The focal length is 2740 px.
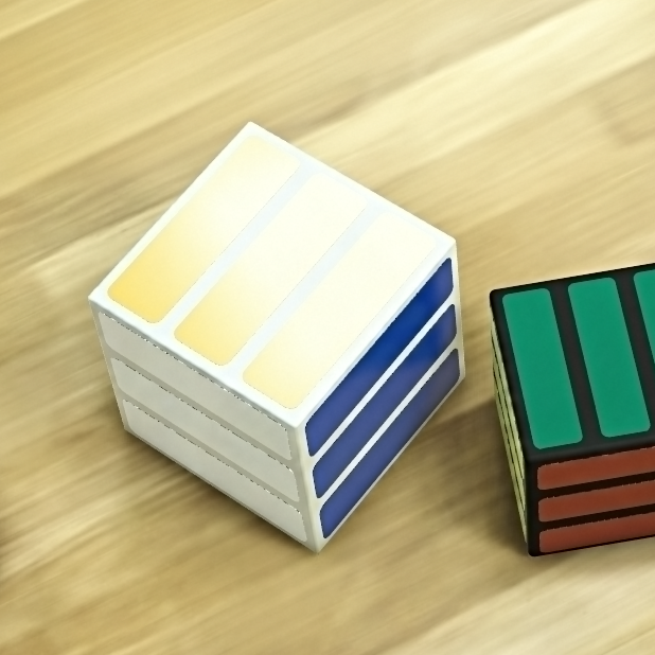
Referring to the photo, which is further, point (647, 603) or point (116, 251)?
point (116, 251)

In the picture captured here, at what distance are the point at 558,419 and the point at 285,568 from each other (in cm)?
9.3

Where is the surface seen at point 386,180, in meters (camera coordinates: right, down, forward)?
(0.017, -0.043, 0.810)

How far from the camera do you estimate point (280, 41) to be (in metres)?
0.841

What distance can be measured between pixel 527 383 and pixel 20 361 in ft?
0.528

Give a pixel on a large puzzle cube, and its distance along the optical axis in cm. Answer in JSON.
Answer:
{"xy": [211, 363], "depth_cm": 69.9}

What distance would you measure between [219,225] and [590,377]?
105 millimetres

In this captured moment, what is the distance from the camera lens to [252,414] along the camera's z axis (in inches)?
27.51

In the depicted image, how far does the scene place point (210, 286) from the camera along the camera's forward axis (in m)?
0.712

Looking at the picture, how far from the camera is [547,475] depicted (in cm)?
70.1

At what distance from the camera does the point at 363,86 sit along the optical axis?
83.0 centimetres

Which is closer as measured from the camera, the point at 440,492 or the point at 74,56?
the point at 440,492

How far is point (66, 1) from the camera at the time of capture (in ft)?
2.810

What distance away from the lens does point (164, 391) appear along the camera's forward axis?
72.7 centimetres

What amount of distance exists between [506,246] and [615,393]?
10.3 centimetres

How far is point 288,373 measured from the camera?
0.695 metres

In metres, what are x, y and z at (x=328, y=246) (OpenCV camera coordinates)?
(0.000, -0.021, 0.715)

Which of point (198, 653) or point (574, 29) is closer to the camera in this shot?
point (198, 653)
